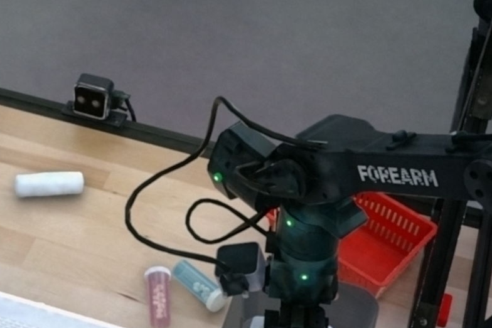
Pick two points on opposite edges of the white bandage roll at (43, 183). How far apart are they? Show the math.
Actual span ≈ 7.9 cm
Opposite edges: (14, 185), (83, 182)
Span in pixels = sqrt((83 - 14)^2 + (185 - 182)^2) = 69 px
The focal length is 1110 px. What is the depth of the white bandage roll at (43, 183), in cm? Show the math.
Distance = focal length * actual span / span in pixels = 1110 * 7.9 / 69 = 127.1 cm
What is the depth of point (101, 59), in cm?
274.5
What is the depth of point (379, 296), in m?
1.185
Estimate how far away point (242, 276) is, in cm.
99.5
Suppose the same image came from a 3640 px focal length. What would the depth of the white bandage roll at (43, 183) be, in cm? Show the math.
Distance = focal length * actual span / span in pixels = 3640 * 7.9 / 69 = 416.8 cm
